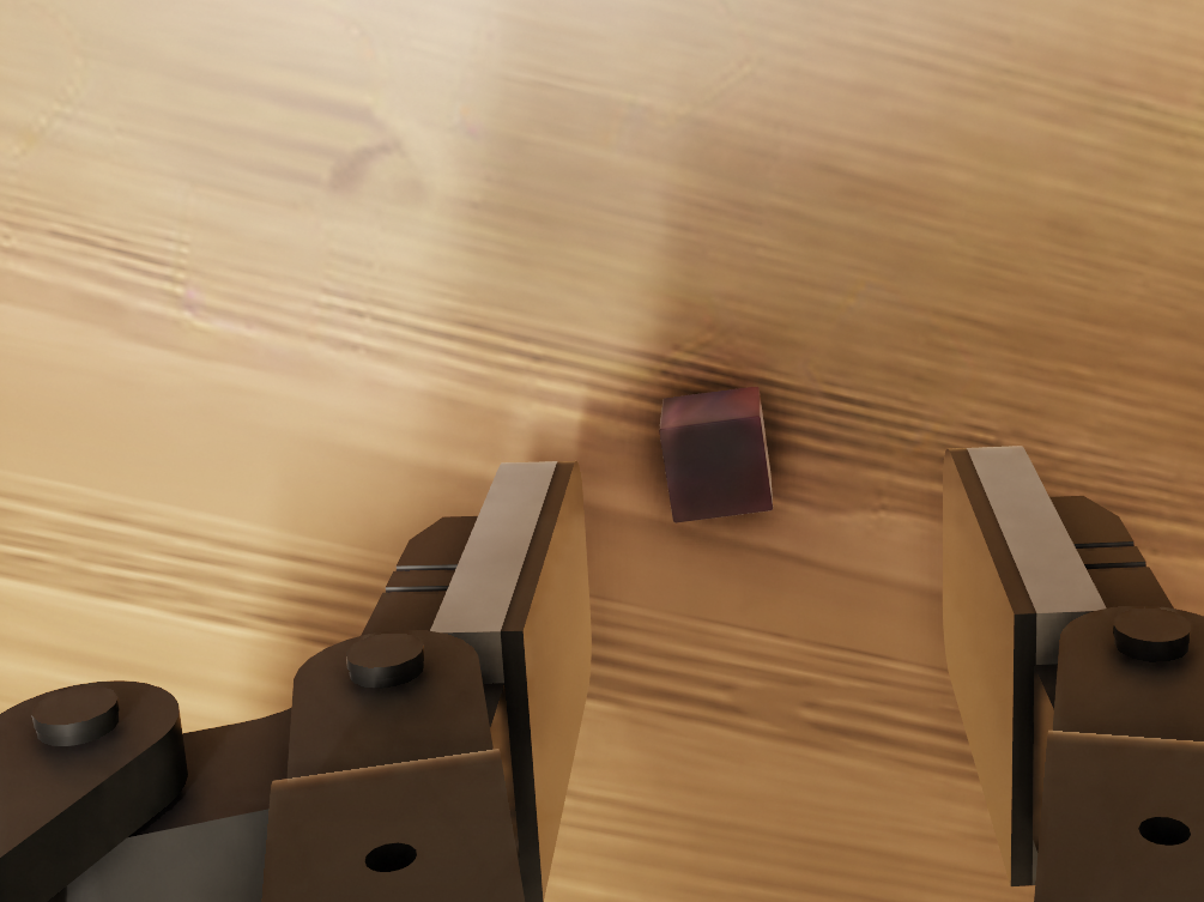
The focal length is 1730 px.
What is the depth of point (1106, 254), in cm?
18.9
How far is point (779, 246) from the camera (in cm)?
18.8
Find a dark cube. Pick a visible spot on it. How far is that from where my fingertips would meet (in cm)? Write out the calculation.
Where the fingertips would meet: pixel (765, 580), depth ≈ 15.4 cm
Dark cube: pixel (739, 480), depth ≈ 18.4 cm
Forward = object depth - fingertip depth = 18.4 - 15.4 = 3.0 cm
Right of the fingertips ≈ -0.3 cm
Down from the fingertips ≈ -0.6 cm
Straight-line distance = √(forward² + right² + down²) = √(3.0² + (-0.3)² + (-0.6)²) = 3.1 cm
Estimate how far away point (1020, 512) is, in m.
0.139
